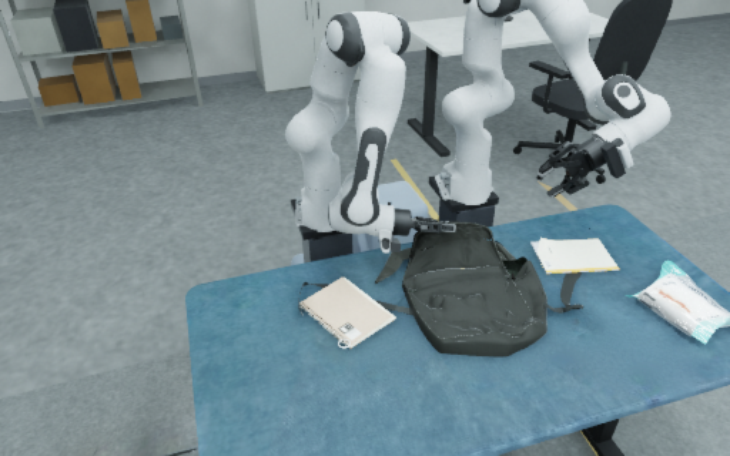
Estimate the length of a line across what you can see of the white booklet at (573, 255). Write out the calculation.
True size ~ 20.8 cm
Opposite edges: (537, 255), (609, 255)
Apparent size = 609 - 537 = 72 px
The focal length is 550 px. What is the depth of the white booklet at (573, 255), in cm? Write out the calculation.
Distance from the camera = focal length * true size / apparent size = 550 * 20.8 / 72 = 158.9 cm
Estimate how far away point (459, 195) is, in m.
1.811
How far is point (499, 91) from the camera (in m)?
1.641
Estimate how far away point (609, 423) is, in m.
1.865
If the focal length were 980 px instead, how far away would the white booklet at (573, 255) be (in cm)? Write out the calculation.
Distance from the camera = focal length * true size / apparent size = 980 * 20.8 / 72 = 283.1 cm
